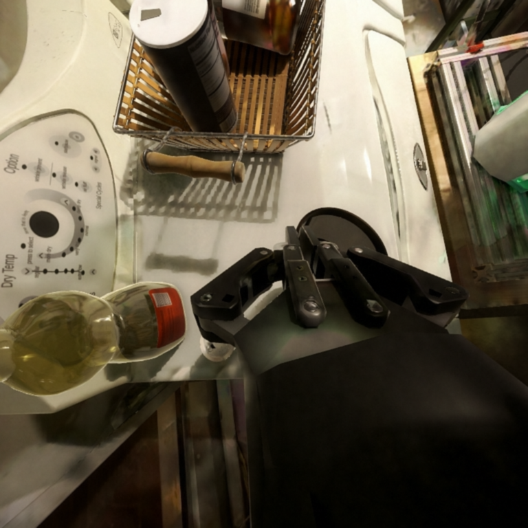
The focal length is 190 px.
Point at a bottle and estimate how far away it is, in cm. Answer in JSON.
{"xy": [145, 315], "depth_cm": 22.3}
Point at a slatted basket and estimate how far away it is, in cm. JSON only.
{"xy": [264, 58], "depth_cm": 33.9}
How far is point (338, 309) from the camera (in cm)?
8.2
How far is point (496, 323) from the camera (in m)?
1.06
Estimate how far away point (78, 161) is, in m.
0.28
